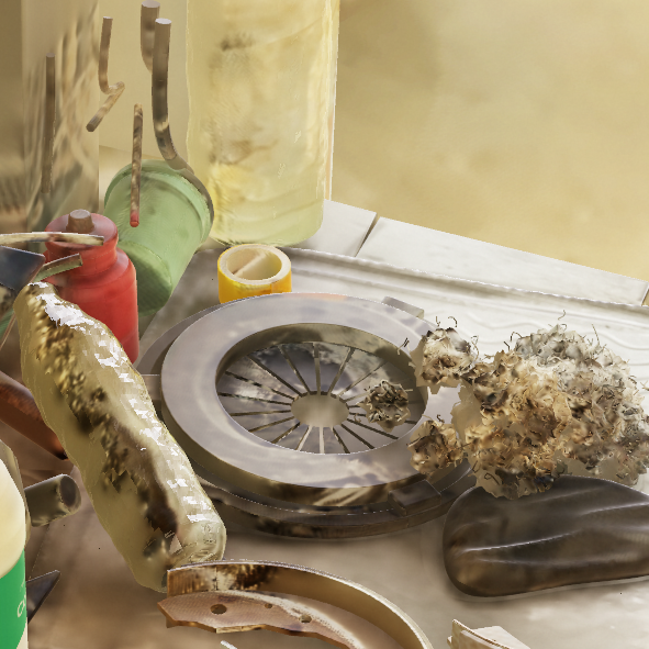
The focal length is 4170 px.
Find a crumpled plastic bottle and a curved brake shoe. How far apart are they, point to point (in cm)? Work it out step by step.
Crumpled plastic bottle: pixel (58, 339), depth: about 248.0 cm
Curved brake shoe: pixel (201, 585), depth: about 240.4 cm
Gap across the image: about 16.6 cm
Depth gap = 248.0 - 240.4 = 7.6 cm
Total distance = sqrt(gap across the image^2 + depth gap^2) = sqrt(16.6^2 + 7.6^2) = 18.3 cm
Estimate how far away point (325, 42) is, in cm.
267.4
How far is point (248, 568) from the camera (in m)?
2.399
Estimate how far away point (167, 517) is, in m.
2.409
